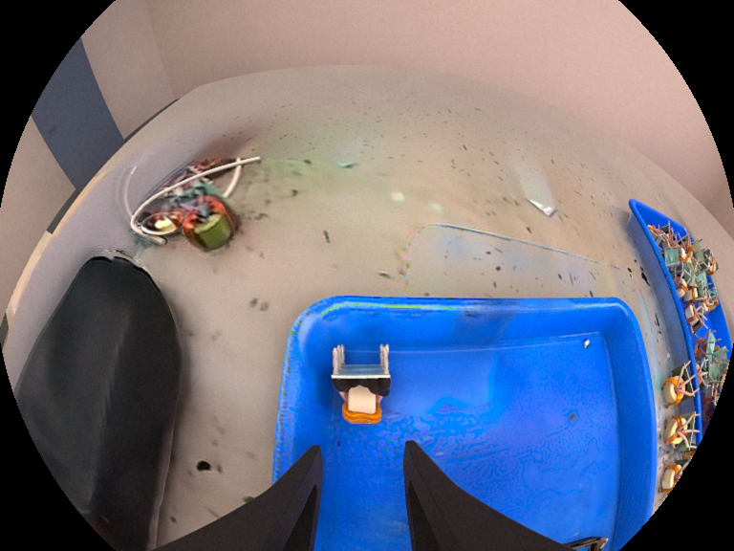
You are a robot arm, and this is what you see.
Would you say pixel (161, 457) sits under 4.4 centimetres away from the camera?
Answer:
No
Roughly how far is pixel (105, 165) from the coil component @ (364, 394) in the actual scene? No need to be exact.
Answer:
Roughly 71 centimetres
Report the depth value at the coil component @ (364, 394). No need to be exact.
Answer:
Roughly 11 centimetres
Report the depth value at pixel (435, 113). No need to be exact.
Answer:
Roughly 33 centimetres
What's the length of the vector from pixel (446, 417) to pixel (359, 86)? No need to be exact.
Answer:
Roughly 51 centimetres
closest to cam between pixel (467, 368) and pixel (359, 86)?
Answer:
Pixel (467, 368)
